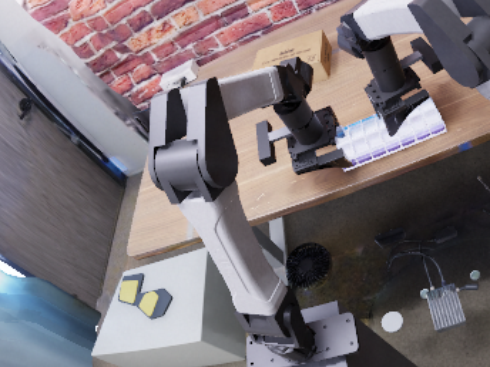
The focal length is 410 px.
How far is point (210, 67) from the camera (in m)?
1.423
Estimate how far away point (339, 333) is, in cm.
59.5
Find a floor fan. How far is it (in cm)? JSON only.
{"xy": [311, 259], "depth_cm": 163.0}
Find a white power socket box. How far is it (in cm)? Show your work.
Pixel: (168, 83)
Opposite edges: (159, 86), (198, 66)
Apparent size = √((198 - 159)² + (86 - 66)²) = 44 px
True size ≈ 15.7 cm
Distance = focal length · true size / apparent size = 410 · 15.7 / 44 = 146.3 cm
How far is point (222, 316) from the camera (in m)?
1.509
